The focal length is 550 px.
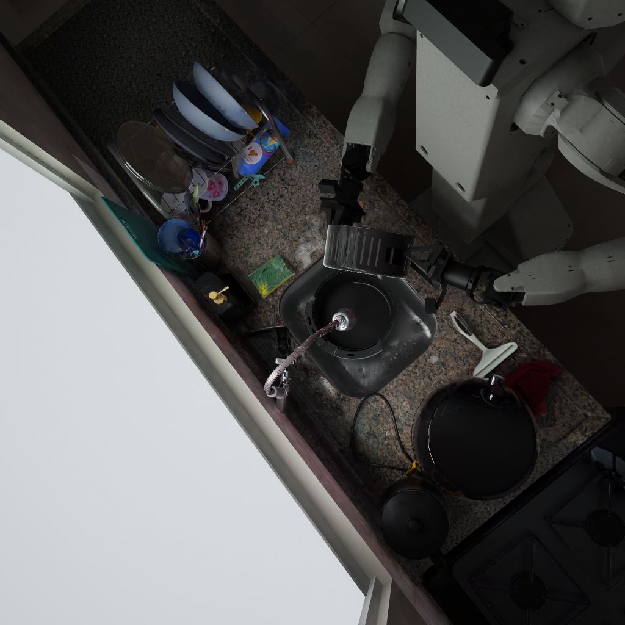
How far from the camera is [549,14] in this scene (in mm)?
813

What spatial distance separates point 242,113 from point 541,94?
2.290ft

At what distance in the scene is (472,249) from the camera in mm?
1938

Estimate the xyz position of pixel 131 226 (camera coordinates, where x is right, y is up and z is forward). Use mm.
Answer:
(-444, 210, 1345)

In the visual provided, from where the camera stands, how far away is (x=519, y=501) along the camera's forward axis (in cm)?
129.2

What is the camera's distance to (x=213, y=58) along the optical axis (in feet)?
4.664

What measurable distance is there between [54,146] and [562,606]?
1.553m

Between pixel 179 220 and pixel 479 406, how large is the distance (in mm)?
854

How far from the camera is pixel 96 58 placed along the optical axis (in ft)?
5.783

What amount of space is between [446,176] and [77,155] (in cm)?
96.6

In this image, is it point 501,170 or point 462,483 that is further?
point 501,170

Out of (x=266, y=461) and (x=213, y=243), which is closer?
(x=266, y=461)

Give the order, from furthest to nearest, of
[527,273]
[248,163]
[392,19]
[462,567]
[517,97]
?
[248,163] > [392,19] > [462,567] > [527,273] > [517,97]

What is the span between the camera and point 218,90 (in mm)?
1267

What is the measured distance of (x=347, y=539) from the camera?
3.720 ft

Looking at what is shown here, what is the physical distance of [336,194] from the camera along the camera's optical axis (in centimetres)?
136.6

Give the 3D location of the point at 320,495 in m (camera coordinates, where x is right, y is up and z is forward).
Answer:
(0.016, -0.386, 1.159)
